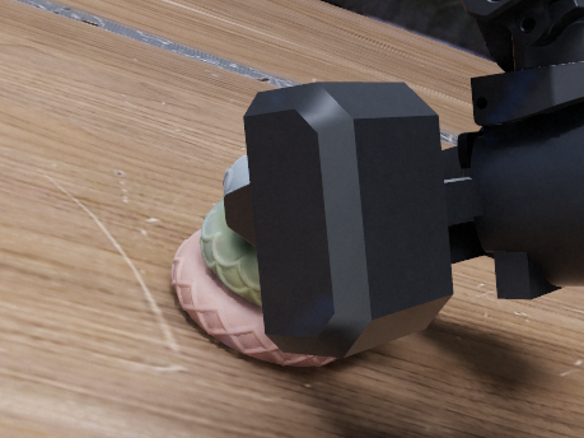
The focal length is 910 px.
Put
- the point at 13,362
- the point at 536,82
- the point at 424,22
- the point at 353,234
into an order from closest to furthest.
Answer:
the point at 353,234, the point at 536,82, the point at 13,362, the point at 424,22

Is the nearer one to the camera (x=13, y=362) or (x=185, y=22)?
(x=13, y=362)

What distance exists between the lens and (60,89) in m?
0.456

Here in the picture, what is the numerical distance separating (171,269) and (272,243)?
149mm

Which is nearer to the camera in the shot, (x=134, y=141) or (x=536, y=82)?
(x=536, y=82)

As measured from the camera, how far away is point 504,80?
233 mm

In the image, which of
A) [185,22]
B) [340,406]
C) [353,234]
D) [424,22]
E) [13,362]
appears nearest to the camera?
[353,234]

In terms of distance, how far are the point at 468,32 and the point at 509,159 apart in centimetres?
64.9

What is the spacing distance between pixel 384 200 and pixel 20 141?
0.784ft

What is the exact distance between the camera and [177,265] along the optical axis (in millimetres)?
330

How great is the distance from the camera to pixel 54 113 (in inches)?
16.89

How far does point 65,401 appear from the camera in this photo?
0.869ft

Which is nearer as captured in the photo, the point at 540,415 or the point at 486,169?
the point at 486,169

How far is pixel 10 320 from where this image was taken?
28.8 cm

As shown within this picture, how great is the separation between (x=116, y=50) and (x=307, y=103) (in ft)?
1.180

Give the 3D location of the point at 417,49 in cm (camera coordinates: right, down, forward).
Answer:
(11.1, -15.0, 80.3)

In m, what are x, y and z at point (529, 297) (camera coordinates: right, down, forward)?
(0.063, 0.021, 0.241)

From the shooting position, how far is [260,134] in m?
0.204

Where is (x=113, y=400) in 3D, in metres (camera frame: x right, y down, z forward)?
(-0.054, 0.055, 0.273)

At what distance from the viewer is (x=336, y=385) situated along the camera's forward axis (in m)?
0.320

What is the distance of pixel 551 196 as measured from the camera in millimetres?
229

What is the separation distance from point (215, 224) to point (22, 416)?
0.098m
